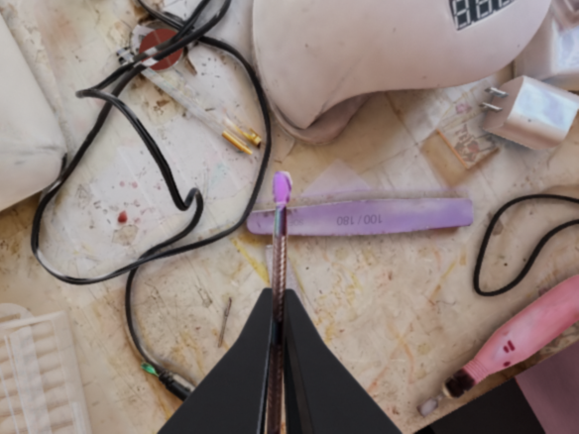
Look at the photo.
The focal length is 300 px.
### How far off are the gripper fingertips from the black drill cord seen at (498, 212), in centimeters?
From the end effector fingertips to the black drill cord seen at (498, 212) it is 22.2 centimeters.

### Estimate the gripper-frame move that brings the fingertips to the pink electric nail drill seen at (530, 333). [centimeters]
The end effector reaches the pink electric nail drill seen at (530, 333) with its fingertips after moving 18.7 centimeters to the right, 10.4 centimeters down and 7.8 centimeters forward.

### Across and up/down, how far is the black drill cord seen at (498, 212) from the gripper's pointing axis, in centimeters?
The in-plane displacement from the gripper axis to the black drill cord seen at (498, 212) amounts to 17.5 centimeters to the right and 3.4 centimeters down.

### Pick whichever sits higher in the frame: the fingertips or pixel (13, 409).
In the frame, the fingertips appear higher than pixel (13, 409).

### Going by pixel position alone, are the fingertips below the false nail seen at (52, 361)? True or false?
False.

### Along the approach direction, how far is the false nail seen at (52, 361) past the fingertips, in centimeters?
Along the tool axis, the false nail seen at (52, 361) sits beyond the tool tip by 5.9 centimeters.

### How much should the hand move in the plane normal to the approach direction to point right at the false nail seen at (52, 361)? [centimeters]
To line the gripper up with the false nail seen at (52, 361) in its own frame, it should move 17.0 centimeters to the left and 13.3 centimeters down.

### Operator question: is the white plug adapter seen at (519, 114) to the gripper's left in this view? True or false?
False.

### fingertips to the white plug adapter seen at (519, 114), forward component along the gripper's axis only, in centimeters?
The forward offset of the white plug adapter seen at (519, 114) from the gripper's fingertips along the tool axis is 14.5 centimeters.

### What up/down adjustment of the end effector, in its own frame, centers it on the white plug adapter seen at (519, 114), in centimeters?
Looking through the wrist camera, the vertical separation between the gripper's forward line and the white plug adapter seen at (519, 114) is 4.0 centimeters up.

